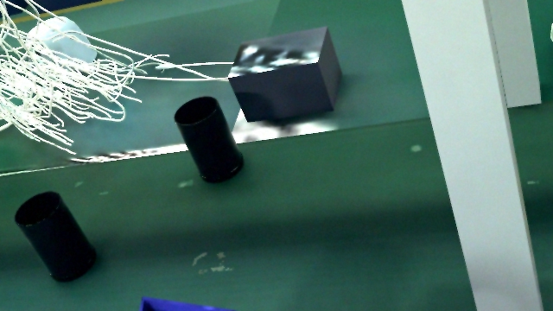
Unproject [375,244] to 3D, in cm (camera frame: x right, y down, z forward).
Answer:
(10.9, 9.8, 91.4)

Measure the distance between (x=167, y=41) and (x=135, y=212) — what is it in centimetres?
46.0

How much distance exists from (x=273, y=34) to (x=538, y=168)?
22.61 inches

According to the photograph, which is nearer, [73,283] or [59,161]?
[73,283]

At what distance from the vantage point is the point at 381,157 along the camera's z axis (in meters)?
1.03

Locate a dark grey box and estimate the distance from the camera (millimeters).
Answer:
(293, 81), 1119 millimeters

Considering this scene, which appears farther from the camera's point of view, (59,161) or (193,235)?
(59,161)

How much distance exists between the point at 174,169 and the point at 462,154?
0.69 m

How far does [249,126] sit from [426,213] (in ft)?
1.12

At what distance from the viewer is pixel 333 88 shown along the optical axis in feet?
3.77

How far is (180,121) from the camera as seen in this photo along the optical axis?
3.530 feet

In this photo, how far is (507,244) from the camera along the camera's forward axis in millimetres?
548

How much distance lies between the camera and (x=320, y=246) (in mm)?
938

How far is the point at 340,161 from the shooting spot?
104.8 centimetres

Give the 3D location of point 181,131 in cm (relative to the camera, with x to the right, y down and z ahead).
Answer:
(-12.0, -3.0, 105.3)

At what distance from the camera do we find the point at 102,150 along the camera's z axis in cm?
124.9

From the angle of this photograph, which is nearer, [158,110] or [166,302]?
[166,302]

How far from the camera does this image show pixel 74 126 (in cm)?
133.4
